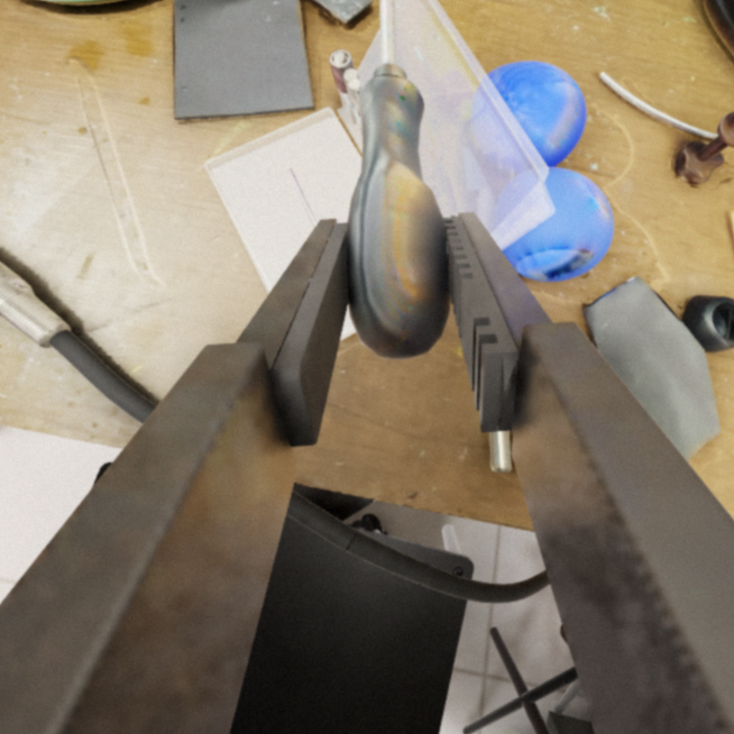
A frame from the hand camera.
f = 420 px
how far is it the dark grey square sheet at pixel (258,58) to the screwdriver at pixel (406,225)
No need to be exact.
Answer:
roughly 17 cm
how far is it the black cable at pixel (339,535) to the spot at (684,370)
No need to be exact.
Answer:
roughly 15 cm
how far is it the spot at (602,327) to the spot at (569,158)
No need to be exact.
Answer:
roughly 8 cm
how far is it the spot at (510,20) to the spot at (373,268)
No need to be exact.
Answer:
roughly 20 cm
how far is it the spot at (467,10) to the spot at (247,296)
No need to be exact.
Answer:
roughly 18 cm
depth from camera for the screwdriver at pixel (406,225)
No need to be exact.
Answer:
roughly 8 cm
